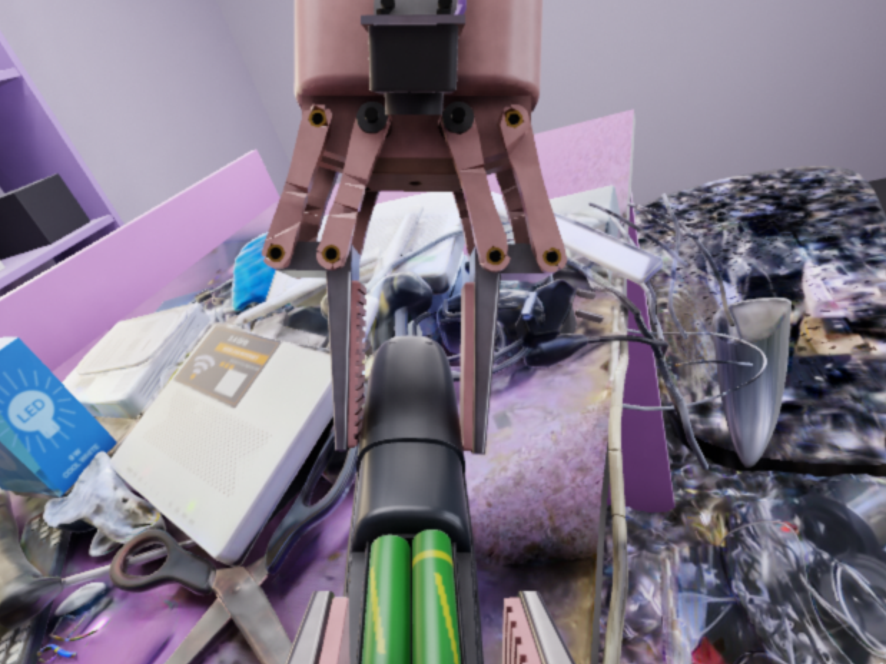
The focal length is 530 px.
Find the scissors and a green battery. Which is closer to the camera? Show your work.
Scissors: at (254, 610), depth ≈ 29.4 cm
Green battery: at (388, 583), depth ≈ 12.4 cm
Comparison: 12.4 < 29.4
Closer to the camera: green battery
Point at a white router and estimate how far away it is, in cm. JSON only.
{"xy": [212, 405], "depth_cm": 38.7}
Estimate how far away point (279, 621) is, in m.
0.285
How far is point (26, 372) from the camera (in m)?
0.392
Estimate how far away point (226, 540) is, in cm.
29.9
